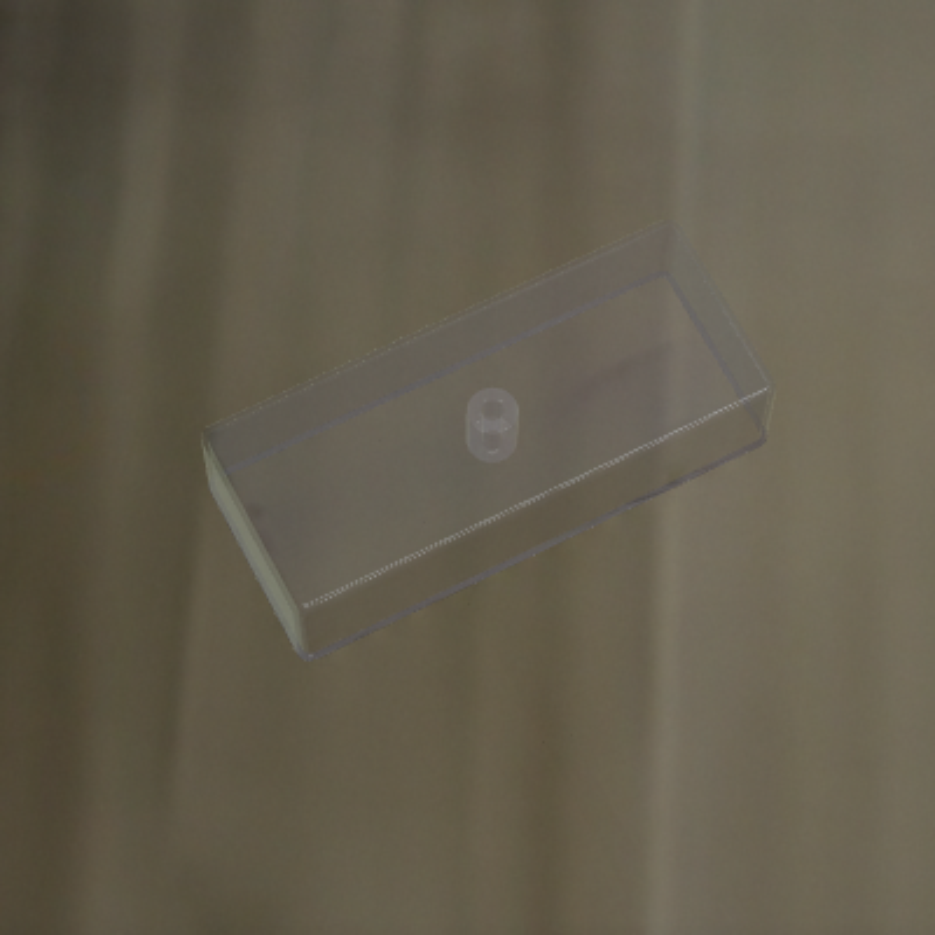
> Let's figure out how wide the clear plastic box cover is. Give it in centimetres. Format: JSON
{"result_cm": 4.3}
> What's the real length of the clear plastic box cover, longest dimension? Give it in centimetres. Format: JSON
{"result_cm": 9.4}
